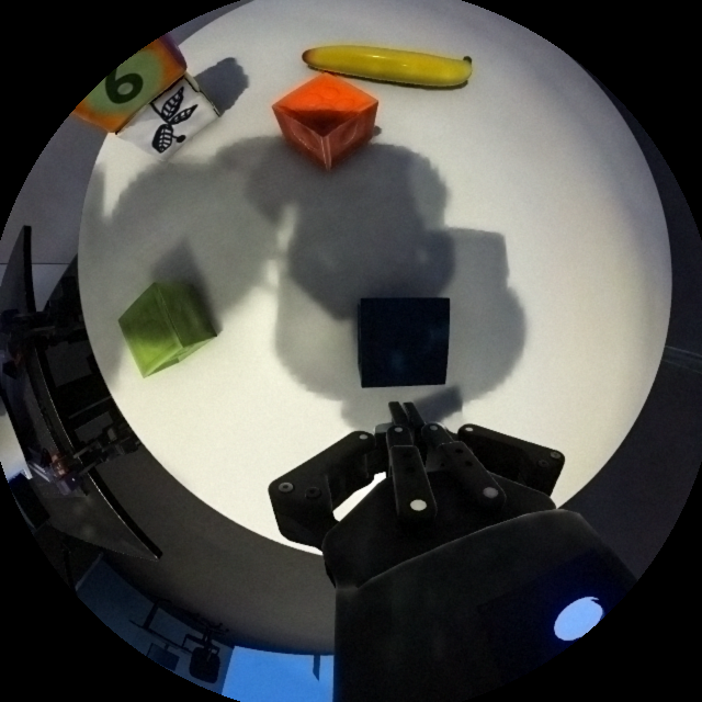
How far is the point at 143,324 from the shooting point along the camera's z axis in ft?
0.479

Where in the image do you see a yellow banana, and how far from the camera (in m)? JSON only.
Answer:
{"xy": [411, 70], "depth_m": 0.123}

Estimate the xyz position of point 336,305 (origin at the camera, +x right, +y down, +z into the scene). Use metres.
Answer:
(-0.012, -0.036, 0.195)

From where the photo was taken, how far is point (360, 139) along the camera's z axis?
0.524 feet

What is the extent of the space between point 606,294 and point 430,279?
0.819 feet

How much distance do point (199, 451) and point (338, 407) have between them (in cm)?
16.3

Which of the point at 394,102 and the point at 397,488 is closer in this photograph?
the point at 397,488

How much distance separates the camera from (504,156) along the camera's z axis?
16.5 centimetres

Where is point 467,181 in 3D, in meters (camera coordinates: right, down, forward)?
(0.104, -0.151, 0.173)

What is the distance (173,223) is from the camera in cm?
17.6

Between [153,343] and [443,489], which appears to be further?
[153,343]

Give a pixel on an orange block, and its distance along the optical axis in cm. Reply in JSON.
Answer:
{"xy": [305, 121], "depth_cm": 11.7}

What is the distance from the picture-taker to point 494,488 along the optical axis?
6.7 centimetres

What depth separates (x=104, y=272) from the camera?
0.594 feet

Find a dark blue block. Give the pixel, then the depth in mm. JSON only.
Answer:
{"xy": [410, 324], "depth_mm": 147}

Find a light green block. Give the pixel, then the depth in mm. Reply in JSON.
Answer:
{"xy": [155, 326], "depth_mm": 145}

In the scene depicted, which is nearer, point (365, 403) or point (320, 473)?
point (320, 473)

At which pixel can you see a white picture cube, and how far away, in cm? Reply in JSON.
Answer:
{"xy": [187, 116], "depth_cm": 12.4}

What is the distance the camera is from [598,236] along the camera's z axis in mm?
178

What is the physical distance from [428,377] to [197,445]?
0.236 metres

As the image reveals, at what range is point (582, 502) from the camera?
82.5cm

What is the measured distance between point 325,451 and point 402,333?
81 millimetres
